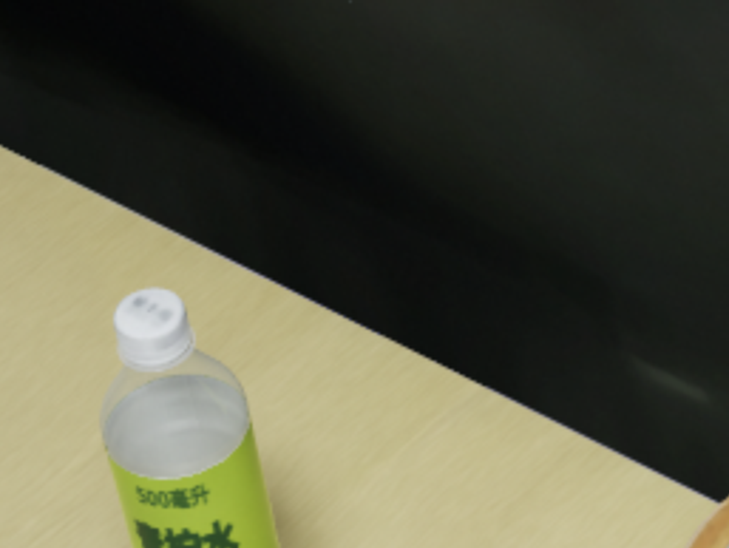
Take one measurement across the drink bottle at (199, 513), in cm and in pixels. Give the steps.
True span ≈ 6.2 cm
Endpoints: (128, 530), (269, 497)
Apparent span = √((269 − 128)² + (530 − 497)²) = 145 px
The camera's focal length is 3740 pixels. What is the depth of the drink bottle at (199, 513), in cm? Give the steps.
Depth = focal length × true span ÷ apparent span = 3740 × 6.2 ÷ 145 = 159.9 cm
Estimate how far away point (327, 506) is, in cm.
177.0
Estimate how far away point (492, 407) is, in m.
1.808
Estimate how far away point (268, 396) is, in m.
1.825
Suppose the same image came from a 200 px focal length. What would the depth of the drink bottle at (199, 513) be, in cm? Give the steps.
Depth = focal length × true span ÷ apparent span = 200 × 6.2 ÷ 145 = 8.6 cm
